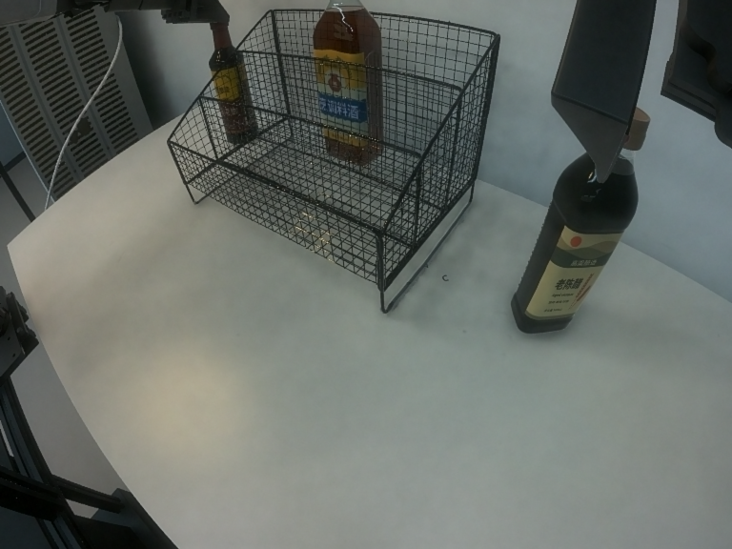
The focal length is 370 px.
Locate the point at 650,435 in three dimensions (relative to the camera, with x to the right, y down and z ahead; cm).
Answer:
(28.5, 16.1, 27.3)

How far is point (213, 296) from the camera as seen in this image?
411 millimetres

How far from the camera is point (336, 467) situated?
287 millimetres

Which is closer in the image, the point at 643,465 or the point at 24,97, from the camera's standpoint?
the point at 643,465

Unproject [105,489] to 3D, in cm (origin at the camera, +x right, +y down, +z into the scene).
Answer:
(-84.9, 70.0, 86.1)

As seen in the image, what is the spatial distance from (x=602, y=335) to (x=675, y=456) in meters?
0.161

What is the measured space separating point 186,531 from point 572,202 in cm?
41.1

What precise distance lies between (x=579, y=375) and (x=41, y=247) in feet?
2.757

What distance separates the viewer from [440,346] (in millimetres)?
360

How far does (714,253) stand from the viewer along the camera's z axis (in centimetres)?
34.7

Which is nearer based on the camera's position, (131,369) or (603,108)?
(603,108)

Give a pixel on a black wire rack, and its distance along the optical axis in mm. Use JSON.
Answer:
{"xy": [411, 253], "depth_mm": 385}

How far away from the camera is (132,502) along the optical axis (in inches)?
26.24

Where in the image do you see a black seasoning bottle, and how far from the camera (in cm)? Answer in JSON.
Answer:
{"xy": [591, 210], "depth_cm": 22.9}

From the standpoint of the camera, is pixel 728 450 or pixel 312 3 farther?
pixel 312 3

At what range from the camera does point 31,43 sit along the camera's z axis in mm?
469

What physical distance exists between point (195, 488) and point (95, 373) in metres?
0.194

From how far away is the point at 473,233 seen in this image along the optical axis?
18.10 inches

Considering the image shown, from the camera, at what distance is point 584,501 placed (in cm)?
24.5
